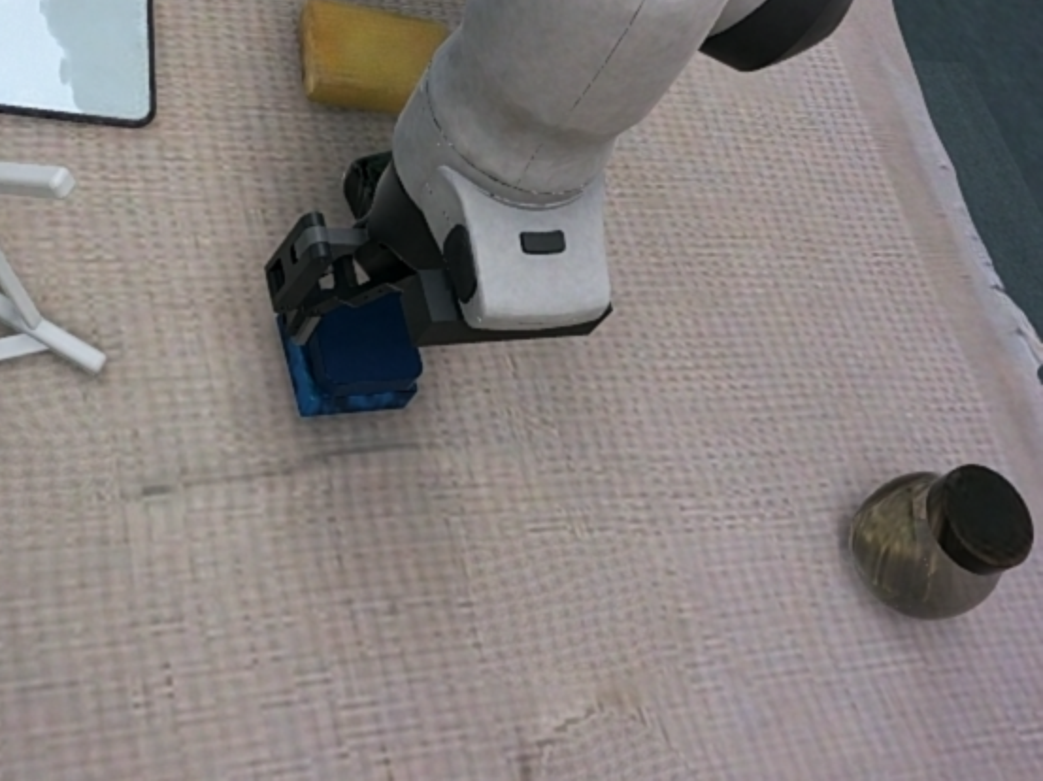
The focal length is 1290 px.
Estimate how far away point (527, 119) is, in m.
0.502
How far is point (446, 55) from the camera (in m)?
0.535
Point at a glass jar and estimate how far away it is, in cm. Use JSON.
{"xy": [908, 580], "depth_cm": 77.1}
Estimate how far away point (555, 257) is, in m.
0.549
